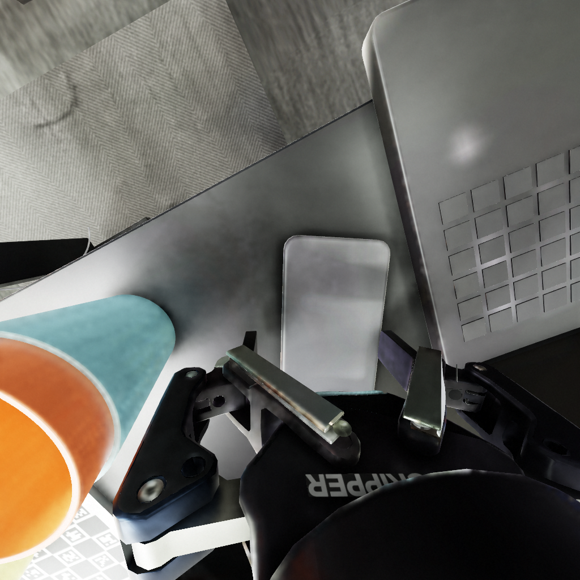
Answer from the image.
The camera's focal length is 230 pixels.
If you measured from the camera, would the surface at 34,547 or the light blue cup near 144,336 be closer? surface at 34,547
How far apart are the light blue cup near 144,336 and the surface at 34,547 in real space, point to point? In millimeters, please. Number only. 78
The surface at 335,52 closer than 320 mm to the lens? True or false? False
Tell me which of the surface at 468,465 and the surface at 137,218 is more distant from the lens. surface at 137,218
